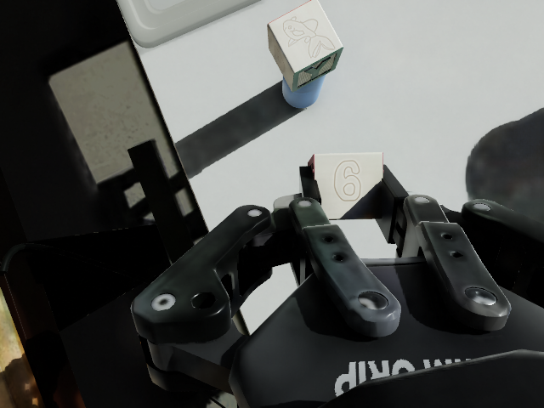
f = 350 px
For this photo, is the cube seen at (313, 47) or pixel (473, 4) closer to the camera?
The cube seen at (313, 47).
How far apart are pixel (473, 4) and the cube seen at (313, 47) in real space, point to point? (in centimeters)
About 17.7 cm.
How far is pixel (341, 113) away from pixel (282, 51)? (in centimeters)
About 10.2 cm.
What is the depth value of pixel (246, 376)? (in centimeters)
About 7.0 cm.
